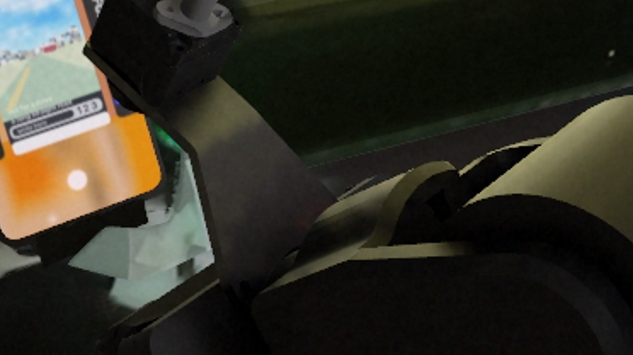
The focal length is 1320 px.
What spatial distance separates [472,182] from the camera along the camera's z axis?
0.304 m

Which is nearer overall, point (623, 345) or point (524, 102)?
point (623, 345)

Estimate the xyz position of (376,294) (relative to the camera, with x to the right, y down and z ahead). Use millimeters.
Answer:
(12, 23, 262)

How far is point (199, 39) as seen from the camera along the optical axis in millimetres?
308

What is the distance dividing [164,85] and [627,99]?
10.6 cm

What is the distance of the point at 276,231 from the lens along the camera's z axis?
0.322 m

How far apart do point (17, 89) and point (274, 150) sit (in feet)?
0.830

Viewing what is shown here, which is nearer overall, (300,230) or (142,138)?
(300,230)

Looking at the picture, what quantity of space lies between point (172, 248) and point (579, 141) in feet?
1.062

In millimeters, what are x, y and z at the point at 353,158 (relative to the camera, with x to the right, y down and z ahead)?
(17, -9, 613)

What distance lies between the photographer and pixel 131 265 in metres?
0.563

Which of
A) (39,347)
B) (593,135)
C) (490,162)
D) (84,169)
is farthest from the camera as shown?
(84,169)

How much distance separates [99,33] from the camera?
12.49 inches

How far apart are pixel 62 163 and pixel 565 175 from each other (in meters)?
0.353

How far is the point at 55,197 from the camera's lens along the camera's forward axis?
0.567 m

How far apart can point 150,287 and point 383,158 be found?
0.127 meters

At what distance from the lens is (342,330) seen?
27.1 centimetres

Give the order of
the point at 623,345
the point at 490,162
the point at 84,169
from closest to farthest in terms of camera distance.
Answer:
the point at 623,345 < the point at 490,162 < the point at 84,169

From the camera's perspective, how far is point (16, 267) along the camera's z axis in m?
0.566

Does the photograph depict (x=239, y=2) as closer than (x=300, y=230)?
No

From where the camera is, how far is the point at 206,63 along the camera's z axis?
12.64 inches

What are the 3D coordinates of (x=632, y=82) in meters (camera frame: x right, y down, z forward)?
(0.149, -0.045, 0.630)

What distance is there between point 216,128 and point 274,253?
34 mm
